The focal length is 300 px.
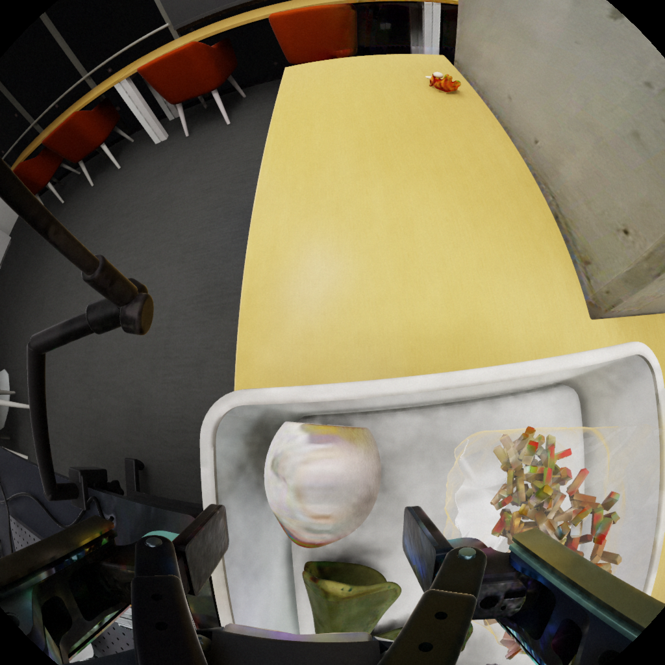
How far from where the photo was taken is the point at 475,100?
440mm

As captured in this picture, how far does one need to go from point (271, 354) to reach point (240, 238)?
117.6cm

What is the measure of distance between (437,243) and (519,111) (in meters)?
0.334

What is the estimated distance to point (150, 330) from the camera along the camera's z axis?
1267mm

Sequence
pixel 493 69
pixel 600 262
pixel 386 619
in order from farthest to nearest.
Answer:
pixel 493 69
pixel 600 262
pixel 386 619

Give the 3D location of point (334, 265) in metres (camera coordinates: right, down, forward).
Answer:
(0.003, -0.081, 0.355)

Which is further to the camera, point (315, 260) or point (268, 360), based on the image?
point (315, 260)

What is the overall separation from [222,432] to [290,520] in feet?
0.209

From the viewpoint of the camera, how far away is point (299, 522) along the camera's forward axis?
0.378 ft

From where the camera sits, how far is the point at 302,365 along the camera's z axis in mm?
323

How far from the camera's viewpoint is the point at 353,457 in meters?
0.125

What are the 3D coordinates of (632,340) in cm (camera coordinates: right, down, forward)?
(41.1, 1.1, 25.9)

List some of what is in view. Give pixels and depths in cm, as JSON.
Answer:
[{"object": "whitish rounded toy", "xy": [301, 488], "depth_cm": 11.6}]

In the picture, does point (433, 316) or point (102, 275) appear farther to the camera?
point (433, 316)

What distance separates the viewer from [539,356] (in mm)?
282

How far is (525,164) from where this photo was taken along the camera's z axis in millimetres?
369

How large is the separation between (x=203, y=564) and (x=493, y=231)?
426mm

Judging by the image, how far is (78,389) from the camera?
124.9 centimetres
